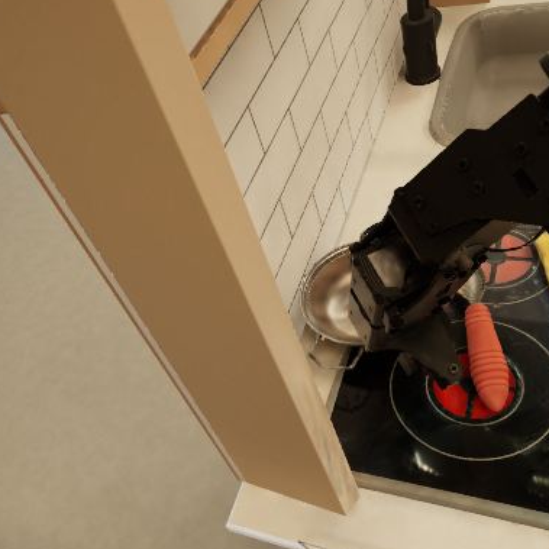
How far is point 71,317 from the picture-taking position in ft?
5.225

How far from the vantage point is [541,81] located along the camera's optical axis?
74.2 cm

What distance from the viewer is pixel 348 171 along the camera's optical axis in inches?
22.63

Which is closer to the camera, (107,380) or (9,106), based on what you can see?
(9,106)

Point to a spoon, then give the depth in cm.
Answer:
(490, 359), 42.2 cm

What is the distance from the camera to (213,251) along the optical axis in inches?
9.17

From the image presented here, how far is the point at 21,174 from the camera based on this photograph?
6.931 ft

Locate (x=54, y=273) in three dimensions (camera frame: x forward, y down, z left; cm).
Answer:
(172.7, -0.4, 58.6)

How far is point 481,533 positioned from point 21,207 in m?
1.871

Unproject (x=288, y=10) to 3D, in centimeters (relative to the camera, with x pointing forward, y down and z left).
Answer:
(43.3, -17.3, -0.9)

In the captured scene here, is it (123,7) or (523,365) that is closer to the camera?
(123,7)

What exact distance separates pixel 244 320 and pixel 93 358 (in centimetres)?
129.7

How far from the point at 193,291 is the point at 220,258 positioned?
1.33 inches

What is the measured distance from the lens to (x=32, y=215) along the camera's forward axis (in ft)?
6.358

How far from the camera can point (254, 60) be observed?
0.392m

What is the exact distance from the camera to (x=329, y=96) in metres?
0.516

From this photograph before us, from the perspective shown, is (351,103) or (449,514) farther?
(351,103)

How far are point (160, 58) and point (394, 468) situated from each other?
0.308 metres
